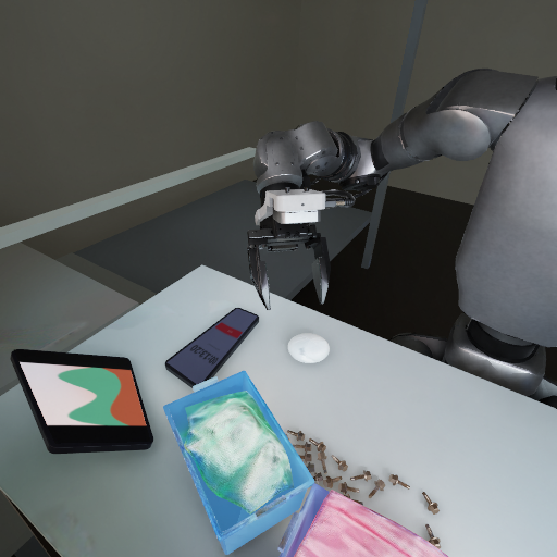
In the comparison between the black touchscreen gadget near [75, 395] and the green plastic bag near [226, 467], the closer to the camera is the green plastic bag.
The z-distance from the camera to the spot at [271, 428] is 360 millimetres.
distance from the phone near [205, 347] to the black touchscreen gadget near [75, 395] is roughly 165 millimetres
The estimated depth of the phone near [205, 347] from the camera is 507 millimetres.
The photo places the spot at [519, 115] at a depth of 350 millimetres.
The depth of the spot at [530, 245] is 387 millimetres.
